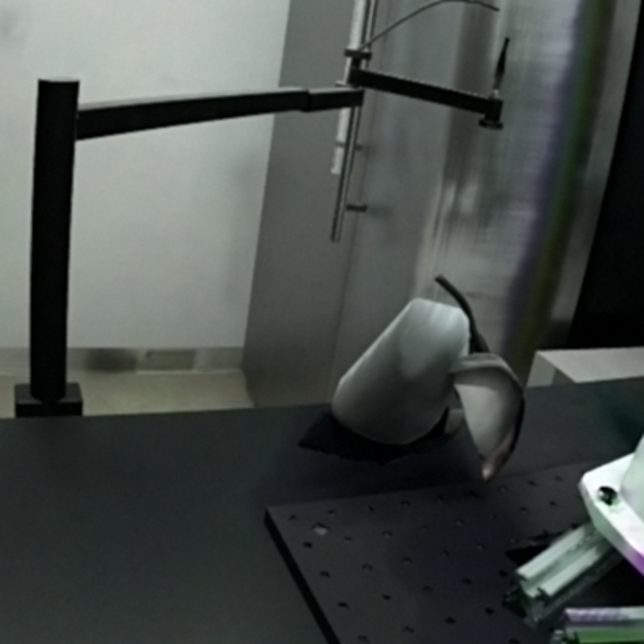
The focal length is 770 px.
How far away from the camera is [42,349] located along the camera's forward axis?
1.643 feet

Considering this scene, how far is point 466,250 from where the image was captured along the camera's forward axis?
137.0 cm

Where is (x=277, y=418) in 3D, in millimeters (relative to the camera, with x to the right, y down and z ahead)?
(-33, 72, 572)

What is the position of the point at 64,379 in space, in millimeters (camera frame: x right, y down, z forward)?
(-181, 41, 522)

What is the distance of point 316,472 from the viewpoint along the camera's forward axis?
51.2 centimetres

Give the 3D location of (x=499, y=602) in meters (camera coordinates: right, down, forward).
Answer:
(0.098, 0.153, 0.396)

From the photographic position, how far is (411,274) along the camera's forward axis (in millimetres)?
1562

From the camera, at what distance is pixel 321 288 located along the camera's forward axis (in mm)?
2079

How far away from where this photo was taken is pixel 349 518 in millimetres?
451

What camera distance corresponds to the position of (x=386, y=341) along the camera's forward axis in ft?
1.408

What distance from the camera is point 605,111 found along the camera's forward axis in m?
1.070

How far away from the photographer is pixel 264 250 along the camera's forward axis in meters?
2.562

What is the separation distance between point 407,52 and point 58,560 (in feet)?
4.665
